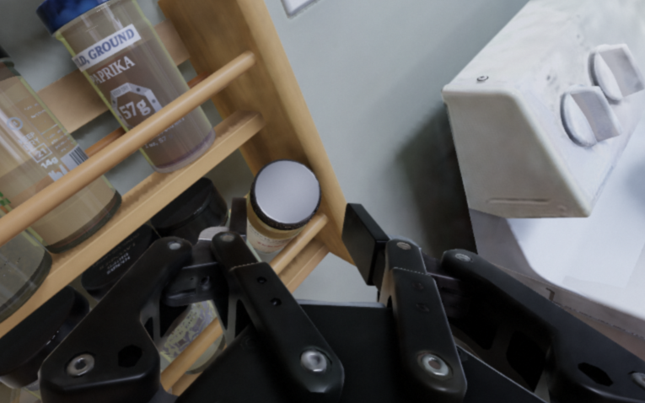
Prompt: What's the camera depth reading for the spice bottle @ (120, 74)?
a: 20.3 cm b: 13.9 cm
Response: b

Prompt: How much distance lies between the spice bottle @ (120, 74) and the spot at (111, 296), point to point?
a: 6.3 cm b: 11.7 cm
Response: b

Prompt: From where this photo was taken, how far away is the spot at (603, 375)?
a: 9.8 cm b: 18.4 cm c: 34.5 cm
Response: a

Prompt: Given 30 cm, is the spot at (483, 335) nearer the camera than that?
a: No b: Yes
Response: b

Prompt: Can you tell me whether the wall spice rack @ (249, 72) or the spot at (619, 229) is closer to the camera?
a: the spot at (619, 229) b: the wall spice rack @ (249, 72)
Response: b

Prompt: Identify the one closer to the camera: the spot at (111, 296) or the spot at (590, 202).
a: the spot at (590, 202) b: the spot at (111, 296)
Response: b

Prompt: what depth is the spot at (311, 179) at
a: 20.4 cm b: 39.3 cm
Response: a

